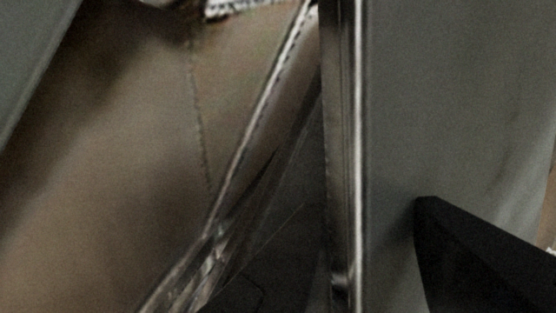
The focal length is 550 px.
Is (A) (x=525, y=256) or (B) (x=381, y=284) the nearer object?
(A) (x=525, y=256)

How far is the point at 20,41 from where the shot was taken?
90 mm

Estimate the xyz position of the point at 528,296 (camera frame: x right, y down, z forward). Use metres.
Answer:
(0.029, 0.016, 0.063)

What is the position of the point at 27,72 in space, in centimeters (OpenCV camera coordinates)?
(-4.3, -1.4, 9.3)

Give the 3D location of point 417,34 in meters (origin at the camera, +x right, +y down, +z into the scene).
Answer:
(0.023, -0.020, 0.089)

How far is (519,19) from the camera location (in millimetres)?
125

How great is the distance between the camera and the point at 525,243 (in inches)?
3.08

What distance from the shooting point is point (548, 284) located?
2.59 inches

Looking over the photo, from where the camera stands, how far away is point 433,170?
10.9cm

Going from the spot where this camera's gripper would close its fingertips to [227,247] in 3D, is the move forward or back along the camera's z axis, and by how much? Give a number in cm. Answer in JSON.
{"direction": "forward", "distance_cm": 2.3}

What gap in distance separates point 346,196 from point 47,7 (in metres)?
0.058

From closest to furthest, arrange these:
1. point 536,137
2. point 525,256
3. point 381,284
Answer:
1. point 525,256
2. point 381,284
3. point 536,137

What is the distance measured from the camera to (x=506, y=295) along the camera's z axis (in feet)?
0.218

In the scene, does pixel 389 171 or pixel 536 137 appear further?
pixel 536 137

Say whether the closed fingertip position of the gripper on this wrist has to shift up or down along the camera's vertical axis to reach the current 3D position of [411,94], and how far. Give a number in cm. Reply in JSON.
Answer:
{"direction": "up", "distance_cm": 2.4}

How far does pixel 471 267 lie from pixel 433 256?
0.050ft

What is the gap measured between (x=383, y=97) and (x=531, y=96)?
0.274ft

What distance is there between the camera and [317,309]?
0.253 ft

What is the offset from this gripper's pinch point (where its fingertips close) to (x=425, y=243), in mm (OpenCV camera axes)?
(10, 2, -12)

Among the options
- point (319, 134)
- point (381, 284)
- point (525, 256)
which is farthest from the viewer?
point (319, 134)

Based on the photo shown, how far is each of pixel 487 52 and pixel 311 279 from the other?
7.0 centimetres

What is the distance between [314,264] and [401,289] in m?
0.044

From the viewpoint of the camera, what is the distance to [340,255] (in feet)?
0.300

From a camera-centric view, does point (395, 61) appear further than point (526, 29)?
No

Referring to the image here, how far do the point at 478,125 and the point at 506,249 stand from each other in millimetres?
52

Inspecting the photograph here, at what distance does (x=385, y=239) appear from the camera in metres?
0.100

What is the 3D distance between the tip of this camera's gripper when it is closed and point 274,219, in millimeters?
26
